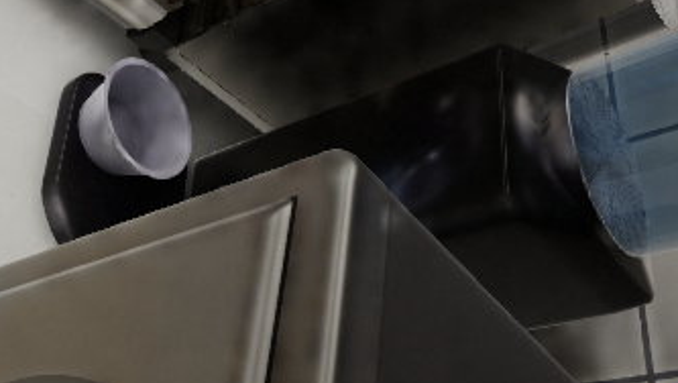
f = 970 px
**So how much further back is the surface at (182, 15) than the surface at (98, 170), then? Tell me briefly.**
Roughly 86 millimetres.

**Can you tell how far the bowl at (115, 123) is from the camera? Answer in a sentence.**
The bowl at (115, 123) sits about 593 millimetres away.

**Need depth of the surface at (497, 329) from the camera. Answer in a sentence.**
It's 361 millimetres away.

**What's the camera's distance to the surface at (269, 78)? Answer in a sentence.**
That's 666 millimetres.

**Estimate the distance from the camera to the surface at (438, 121). Tell me briefly.**
Depth: 555 millimetres.

**Can you see whether the surface at (90, 47) or the surface at (290, 367) is farther from the camera? Answer in a sentence.**
The surface at (90, 47) sits farther back.

**Next, the distance between the surface at (290, 367) and the bowl at (115, 123). Tell me briefly.**
Around 359 millimetres, point to point.

